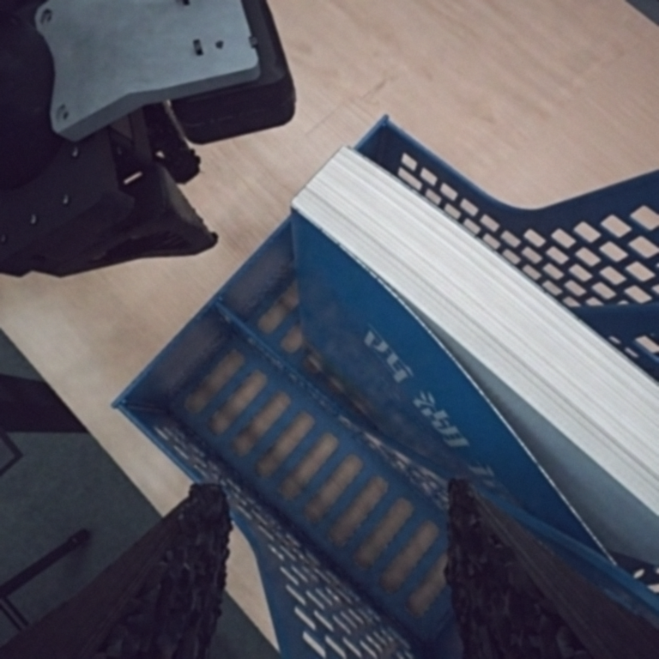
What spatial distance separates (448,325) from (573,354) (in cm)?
3.8

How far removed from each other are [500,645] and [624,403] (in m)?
0.10

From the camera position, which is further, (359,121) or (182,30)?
(359,121)

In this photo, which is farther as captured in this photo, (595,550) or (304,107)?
(304,107)

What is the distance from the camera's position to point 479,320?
0.15 m

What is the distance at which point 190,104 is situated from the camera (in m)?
0.16

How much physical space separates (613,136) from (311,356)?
327 millimetres

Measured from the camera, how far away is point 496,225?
41.4 cm

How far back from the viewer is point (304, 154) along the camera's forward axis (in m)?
0.43

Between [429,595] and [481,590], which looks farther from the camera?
[429,595]

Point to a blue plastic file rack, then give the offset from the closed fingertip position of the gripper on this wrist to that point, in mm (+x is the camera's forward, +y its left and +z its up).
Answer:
(154, 408), offset (250, 122, -20)

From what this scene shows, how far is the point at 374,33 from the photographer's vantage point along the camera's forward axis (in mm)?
452

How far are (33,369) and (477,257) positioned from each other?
1.03 meters

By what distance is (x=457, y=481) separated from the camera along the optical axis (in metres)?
0.09

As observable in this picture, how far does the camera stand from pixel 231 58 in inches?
5.94

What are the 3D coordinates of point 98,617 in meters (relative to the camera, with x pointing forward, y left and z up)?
(0.052, 0.024, -0.030)

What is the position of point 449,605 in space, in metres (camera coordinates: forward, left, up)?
(0.348, -0.084, -0.193)

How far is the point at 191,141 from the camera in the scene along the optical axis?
0.574 feet
